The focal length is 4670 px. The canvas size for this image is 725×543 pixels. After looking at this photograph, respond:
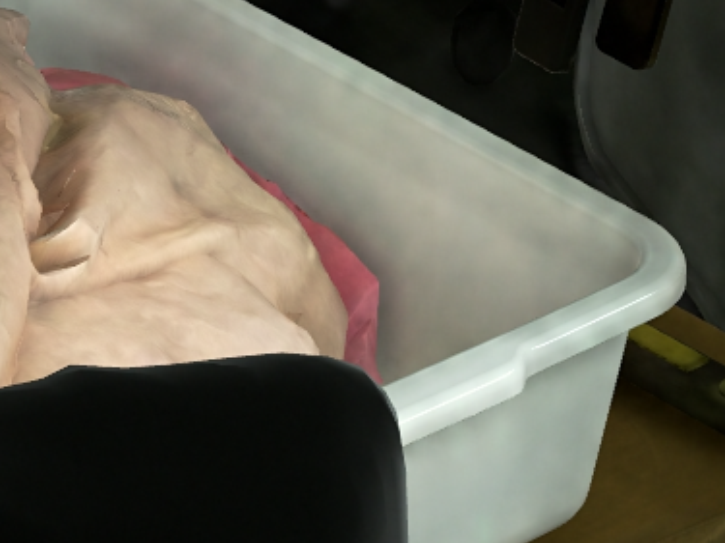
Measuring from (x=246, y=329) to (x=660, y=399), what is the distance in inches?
6.95

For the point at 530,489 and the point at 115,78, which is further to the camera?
the point at 115,78

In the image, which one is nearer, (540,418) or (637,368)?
(540,418)

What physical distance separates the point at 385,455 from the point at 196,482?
0.05m

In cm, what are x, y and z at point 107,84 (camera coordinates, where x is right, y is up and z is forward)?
(-8.2, 6.1, 150.9)

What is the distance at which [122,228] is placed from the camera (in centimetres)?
143.1

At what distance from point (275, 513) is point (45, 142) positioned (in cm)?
81.0

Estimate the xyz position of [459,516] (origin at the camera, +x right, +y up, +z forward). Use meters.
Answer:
(0.029, -0.074, 1.405)

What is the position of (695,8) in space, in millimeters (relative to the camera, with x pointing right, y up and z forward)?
(245, 194, 3440)

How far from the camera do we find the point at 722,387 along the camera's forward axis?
1529 millimetres

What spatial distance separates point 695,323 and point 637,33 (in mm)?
165

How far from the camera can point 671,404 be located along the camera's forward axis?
1535 millimetres

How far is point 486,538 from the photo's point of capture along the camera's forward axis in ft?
4.67

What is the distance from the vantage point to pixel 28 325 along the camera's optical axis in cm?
138.5

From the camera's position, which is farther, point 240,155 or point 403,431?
point 240,155

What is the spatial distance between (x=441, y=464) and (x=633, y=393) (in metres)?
0.18

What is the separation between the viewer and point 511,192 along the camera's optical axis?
1.47 m

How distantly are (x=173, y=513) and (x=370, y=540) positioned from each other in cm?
4.7

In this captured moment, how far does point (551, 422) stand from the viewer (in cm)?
141.7

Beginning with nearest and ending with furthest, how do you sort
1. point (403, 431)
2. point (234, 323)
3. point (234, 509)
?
point (234, 509) → point (403, 431) → point (234, 323)

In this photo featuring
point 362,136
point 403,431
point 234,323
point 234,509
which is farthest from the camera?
point 362,136

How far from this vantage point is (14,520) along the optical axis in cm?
64.6

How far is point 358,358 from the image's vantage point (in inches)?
59.70
